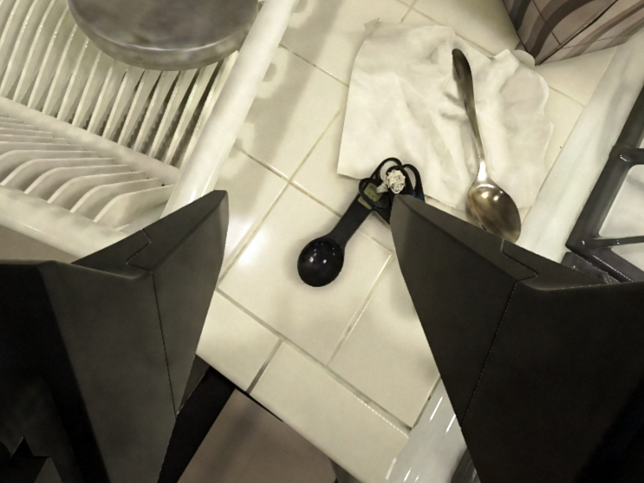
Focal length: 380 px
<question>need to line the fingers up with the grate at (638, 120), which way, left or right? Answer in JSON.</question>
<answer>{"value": "right"}</answer>
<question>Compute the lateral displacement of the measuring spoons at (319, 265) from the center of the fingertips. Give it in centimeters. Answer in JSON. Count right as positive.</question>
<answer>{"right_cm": 2.2}</answer>
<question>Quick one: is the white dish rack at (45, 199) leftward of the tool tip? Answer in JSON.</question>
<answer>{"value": true}</answer>
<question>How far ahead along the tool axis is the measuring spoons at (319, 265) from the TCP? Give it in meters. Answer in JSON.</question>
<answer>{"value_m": 0.160}</answer>
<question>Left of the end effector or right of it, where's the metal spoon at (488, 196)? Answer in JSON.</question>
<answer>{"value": "right"}</answer>
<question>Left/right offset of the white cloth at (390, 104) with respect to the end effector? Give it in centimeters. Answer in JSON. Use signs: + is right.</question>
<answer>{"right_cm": 8.9}</answer>
